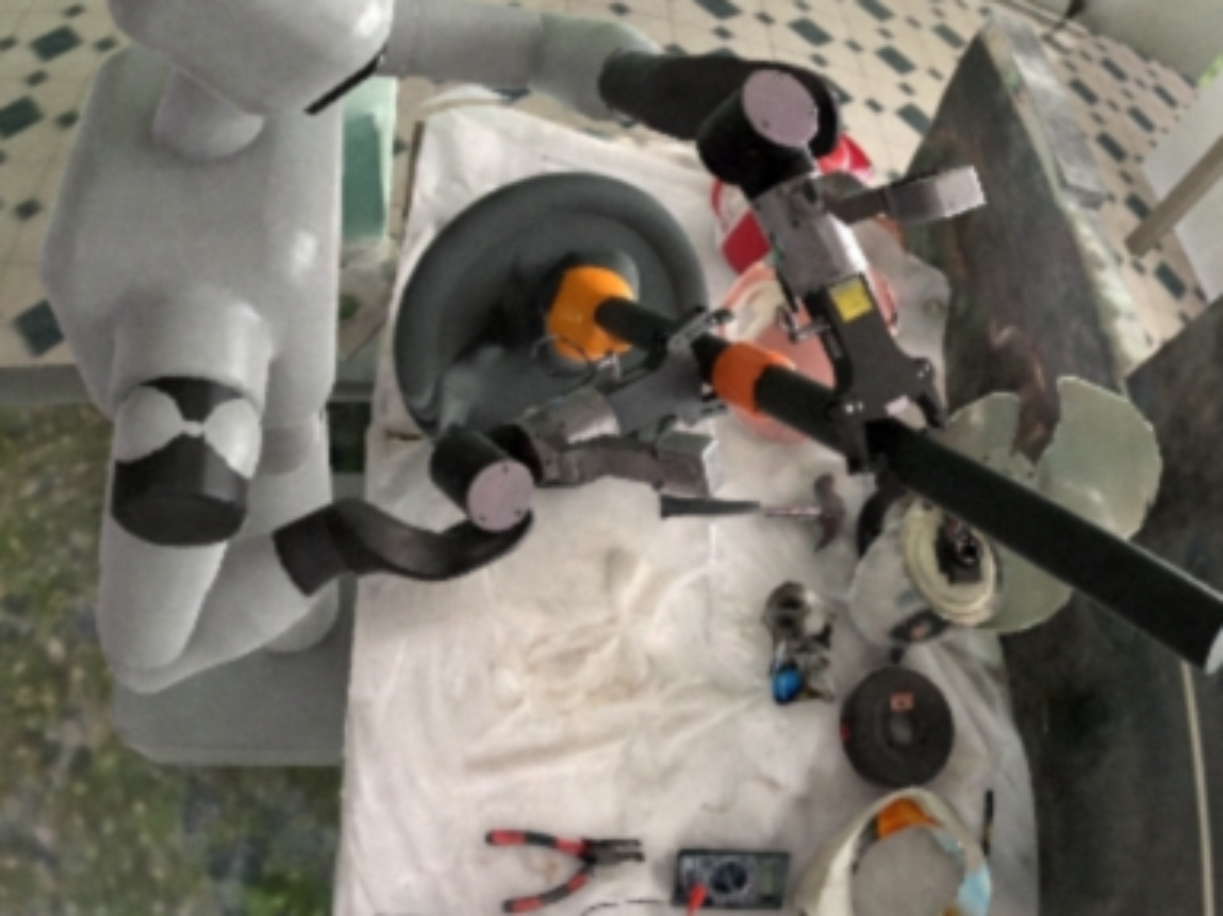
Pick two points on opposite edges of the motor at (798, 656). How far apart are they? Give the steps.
True size ≈ 14.4 cm
Edge pixels: (798, 580), (798, 701)
Apparent size = 701 − 580 = 121 px
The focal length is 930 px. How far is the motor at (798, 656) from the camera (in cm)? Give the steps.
Depth = focal length × true size / apparent size = 930 × 14.4 / 121 = 110.7 cm
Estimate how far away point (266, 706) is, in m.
1.41
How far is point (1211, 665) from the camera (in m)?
0.39
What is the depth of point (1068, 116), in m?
1.37
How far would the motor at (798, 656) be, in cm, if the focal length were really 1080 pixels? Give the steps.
Depth = focal length × true size / apparent size = 1080 × 14.4 / 121 = 128.5 cm
